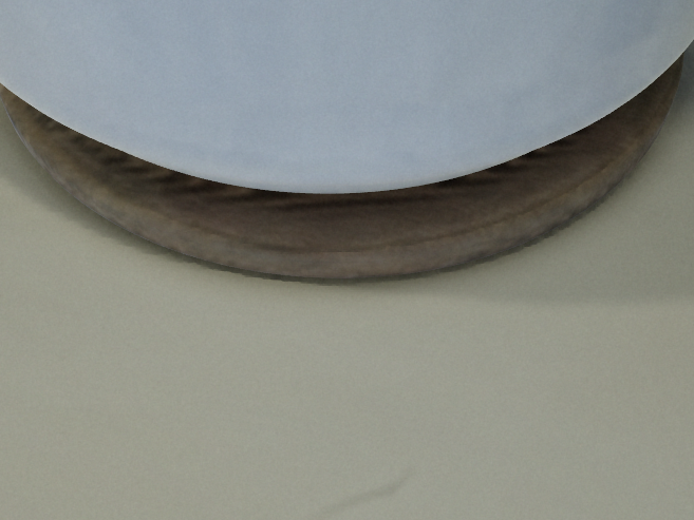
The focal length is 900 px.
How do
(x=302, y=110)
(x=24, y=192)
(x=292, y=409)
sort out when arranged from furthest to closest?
(x=24, y=192)
(x=292, y=409)
(x=302, y=110)

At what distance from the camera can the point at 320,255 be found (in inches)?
7.39

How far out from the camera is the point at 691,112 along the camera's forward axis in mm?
231

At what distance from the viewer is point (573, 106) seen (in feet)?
0.552

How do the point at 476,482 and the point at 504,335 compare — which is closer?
the point at 476,482

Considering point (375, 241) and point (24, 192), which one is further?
point (24, 192)

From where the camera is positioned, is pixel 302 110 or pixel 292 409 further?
pixel 292 409

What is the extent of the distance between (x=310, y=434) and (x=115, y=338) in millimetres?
46

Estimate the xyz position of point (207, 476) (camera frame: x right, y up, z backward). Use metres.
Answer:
(-0.026, -0.040, -0.167)

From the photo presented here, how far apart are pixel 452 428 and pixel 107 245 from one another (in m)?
0.086

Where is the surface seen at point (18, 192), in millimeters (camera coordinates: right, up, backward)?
(-77, 16, -209)

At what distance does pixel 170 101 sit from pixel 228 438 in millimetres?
64

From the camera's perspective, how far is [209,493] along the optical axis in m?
0.165

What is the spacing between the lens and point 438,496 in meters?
0.166

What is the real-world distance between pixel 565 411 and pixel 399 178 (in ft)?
0.184

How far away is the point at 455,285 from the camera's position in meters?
0.196

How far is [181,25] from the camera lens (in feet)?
0.465

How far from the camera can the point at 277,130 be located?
0.157 metres

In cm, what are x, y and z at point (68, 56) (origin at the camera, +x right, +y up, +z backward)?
(-4.9, 3.6, -15.7)

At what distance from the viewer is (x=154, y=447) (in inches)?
6.71

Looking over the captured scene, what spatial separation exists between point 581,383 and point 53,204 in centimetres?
12.4

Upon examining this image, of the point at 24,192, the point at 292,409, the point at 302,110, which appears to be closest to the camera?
the point at 302,110

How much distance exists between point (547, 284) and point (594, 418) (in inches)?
1.29
